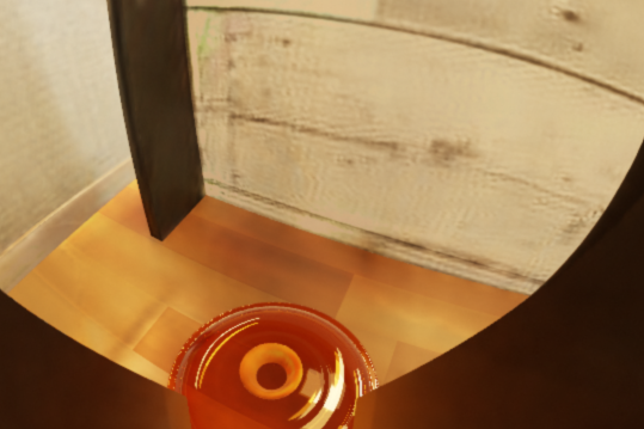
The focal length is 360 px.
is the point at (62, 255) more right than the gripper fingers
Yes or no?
No.

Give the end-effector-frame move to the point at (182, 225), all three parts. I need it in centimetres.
5.6 cm left; 2.1 cm up; 14.2 cm forward.

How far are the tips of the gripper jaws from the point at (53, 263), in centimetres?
17.3 cm.

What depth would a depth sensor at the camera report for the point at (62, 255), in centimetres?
18.6 cm.

